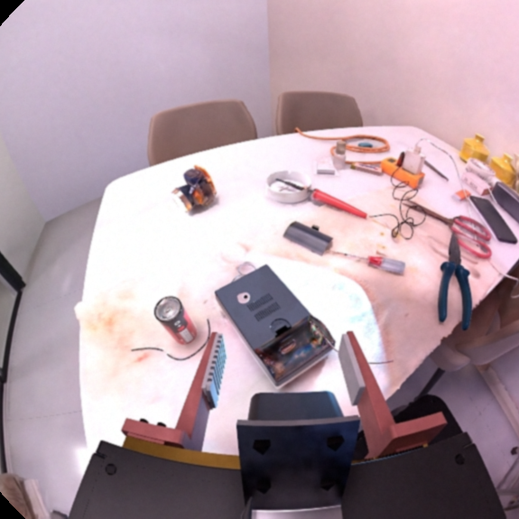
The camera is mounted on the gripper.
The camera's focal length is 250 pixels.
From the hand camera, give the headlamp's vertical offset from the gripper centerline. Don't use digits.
Two inches up.

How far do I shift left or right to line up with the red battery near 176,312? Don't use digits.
Four inches left.

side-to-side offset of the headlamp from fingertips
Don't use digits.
Five inches left.

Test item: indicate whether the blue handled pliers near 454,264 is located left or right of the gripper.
Right.

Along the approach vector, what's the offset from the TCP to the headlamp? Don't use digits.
Thirteen inches.

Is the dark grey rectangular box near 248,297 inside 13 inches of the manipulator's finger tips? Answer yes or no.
Yes.

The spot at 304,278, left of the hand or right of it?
Right.

